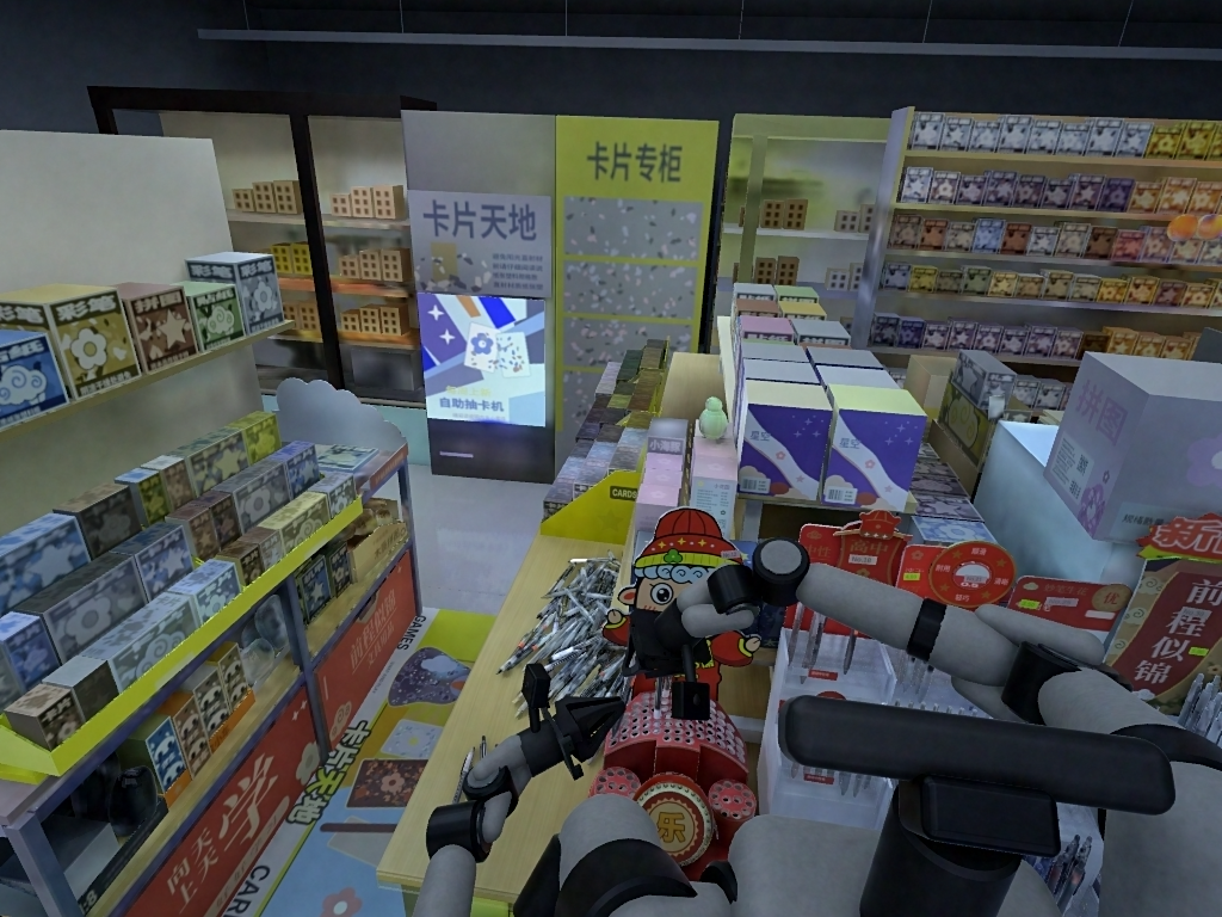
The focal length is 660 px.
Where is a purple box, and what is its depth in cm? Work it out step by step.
Position in the image: (784, 448)
Endpoints: (777, 496), (789, 383)
Size in the image = √((789 - 777)² + (496 - 383)²) = 114 px
Actual size ≈ 20.3 cm
Distance from the camera = focal length × actual size / size in the image = 660 × 20.3 / 114 = 117.5 cm
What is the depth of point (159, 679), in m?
1.28
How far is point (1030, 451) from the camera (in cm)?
118.1
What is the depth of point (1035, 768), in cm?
31.0
